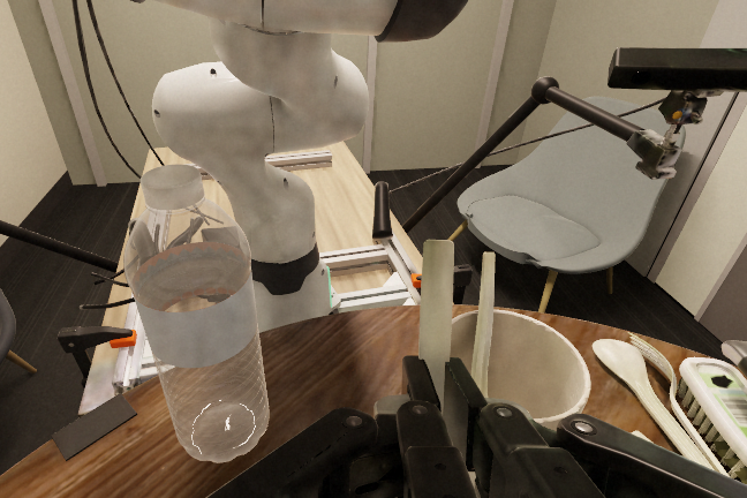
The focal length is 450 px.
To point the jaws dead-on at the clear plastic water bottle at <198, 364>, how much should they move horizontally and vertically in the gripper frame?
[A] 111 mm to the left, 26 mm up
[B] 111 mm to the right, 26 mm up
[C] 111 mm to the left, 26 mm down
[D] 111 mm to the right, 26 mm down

[C]

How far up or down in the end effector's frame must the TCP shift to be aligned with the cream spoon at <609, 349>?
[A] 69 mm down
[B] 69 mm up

[A]

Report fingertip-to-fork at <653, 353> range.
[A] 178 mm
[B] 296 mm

[B]

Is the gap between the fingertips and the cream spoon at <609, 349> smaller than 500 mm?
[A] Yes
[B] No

[A]

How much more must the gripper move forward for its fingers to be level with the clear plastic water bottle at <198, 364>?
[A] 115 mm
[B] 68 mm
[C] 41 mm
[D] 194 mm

[B]

